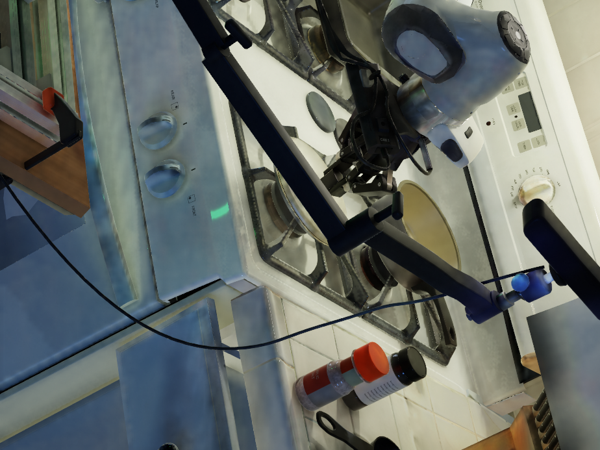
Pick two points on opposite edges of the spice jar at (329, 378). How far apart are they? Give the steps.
Actual size ≈ 4.4 cm
Edge pixels: (322, 365), (339, 398)
Size in the image = √((339 − 322)² + (398 − 365)²) = 37 px
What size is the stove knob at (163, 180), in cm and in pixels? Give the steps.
Actual size ≈ 5.4 cm
Edge pixels: (149, 192), (182, 165)
Size in the image = √((182 − 149)² + (192 − 165)²) = 43 px
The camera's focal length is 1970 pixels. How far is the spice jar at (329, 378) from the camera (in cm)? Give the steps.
Depth = focal length × actual size / size in the image = 1970 × 4.4 / 37 = 234.3 cm
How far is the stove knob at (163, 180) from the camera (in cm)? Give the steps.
Depth = focal length × actual size / size in the image = 1970 × 5.4 / 43 = 247.4 cm
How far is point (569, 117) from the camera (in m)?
2.943
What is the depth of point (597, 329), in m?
2.436
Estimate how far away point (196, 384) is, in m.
2.384
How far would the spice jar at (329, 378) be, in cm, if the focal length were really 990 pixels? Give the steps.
Depth = focal length × actual size / size in the image = 990 × 4.4 / 37 = 117.7 cm
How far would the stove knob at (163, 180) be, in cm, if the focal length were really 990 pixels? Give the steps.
Depth = focal length × actual size / size in the image = 990 × 5.4 / 43 = 124.3 cm
